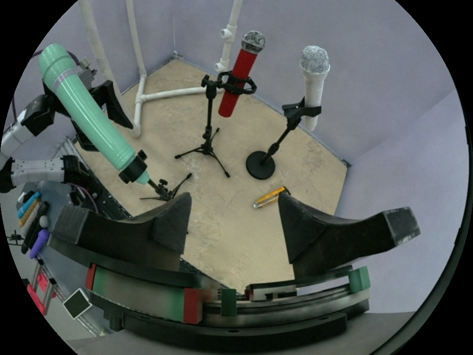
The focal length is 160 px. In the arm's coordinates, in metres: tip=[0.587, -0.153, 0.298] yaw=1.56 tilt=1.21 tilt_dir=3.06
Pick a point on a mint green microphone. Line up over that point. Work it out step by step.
Mint green microphone: at (108, 132)
Where the gripper would land: (213, 219)
Error right in the picture ≈ -0.139 m
Error up in the picture ≈ 0.054 m
Picture right, in the arm's axes = (cos(yaw), sin(yaw)) = (cos(1.56), sin(1.56)) = (0.011, 1.000)
Picture up, in the arm's axes = (-sin(yaw), cos(yaw)) = (-1.000, 0.011)
Move = error right × picture right + error up × picture up = -0.139 × (0.011, 1.000) + 0.054 × (-1.000, 0.011) = (-0.056, -0.138) m
Goal = tip + move = (0.587, -0.153) + (-0.056, -0.138) = (0.531, -0.291) m
Length of the move = √((-0.056)² + (-0.138)²) = 0.149 m
Lined up already (within 0.02 m)? 0.149 ≥ 0.02, so no
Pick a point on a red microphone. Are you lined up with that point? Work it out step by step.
Red microphone: at (244, 60)
Where the gripper would land: (213, 219)
Error right in the picture ≈ 0.027 m
Error up in the picture ≈ 0.280 m
Picture right, in the arm's axes = (cos(yaw), sin(yaw)) = (cos(1.56), sin(1.56)) = (0.011, 1.000)
Picture up, in the arm's axes = (-sin(yaw), cos(yaw)) = (-1.000, 0.011)
Move = error right × picture right + error up × picture up = 0.027 × (0.011, 1.000) + 0.280 × (-1.000, 0.011) = (-0.280, 0.030) m
Goal = tip + move = (0.587, -0.153) + (-0.280, 0.030) = (0.307, -0.123) m
Length of the move = √((-0.280)² + 0.030²) = 0.282 m
Lined up (within 0.02 m)? 0.282 ≥ 0.02, so no
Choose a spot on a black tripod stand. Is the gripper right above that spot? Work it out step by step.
Black tripod stand: at (238, 89)
Where the gripper would land: (213, 219)
Error right in the picture ≈ 0.023 m
Error up in the picture ≈ 0.238 m
Picture right, in the arm's axes = (cos(yaw), sin(yaw)) = (cos(1.56), sin(1.56)) = (0.011, 1.000)
Picture up, in the arm's axes = (-sin(yaw), cos(yaw)) = (-1.000, 0.011)
Move = error right × picture right + error up × picture up = 0.023 × (0.011, 1.000) + 0.238 × (-1.000, 0.011) = (-0.238, 0.026) m
Goal = tip + move = (0.587, -0.153) + (-0.238, 0.026) = (0.349, -0.127) m
Length of the move = √((-0.238)² + 0.026²) = 0.239 m
Lined up (within 0.02 m)? 0.239 ≥ 0.02, so no
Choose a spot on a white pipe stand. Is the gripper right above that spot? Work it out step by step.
White pipe stand: at (100, 60)
Where the gripper would land: (213, 219)
Error right in the picture ≈ -0.304 m
Error up in the picture ≈ 0.284 m
Picture right, in the arm's axes = (cos(yaw), sin(yaw)) = (cos(1.56), sin(1.56)) = (0.011, 1.000)
Picture up, in the arm's axes = (-sin(yaw), cos(yaw)) = (-1.000, 0.011)
Move = error right × picture right + error up × picture up = -0.304 × (0.011, 1.000) + 0.284 × (-1.000, 0.011) = (-0.287, -0.301) m
Goal = tip + move = (0.587, -0.153) + (-0.287, -0.301) = (0.300, -0.454) m
Length of the move = √((-0.287)² + (-0.301)²) = 0.416 m
Lined up (within 0.02 m)? 0.416 ≥ 0.02, so no
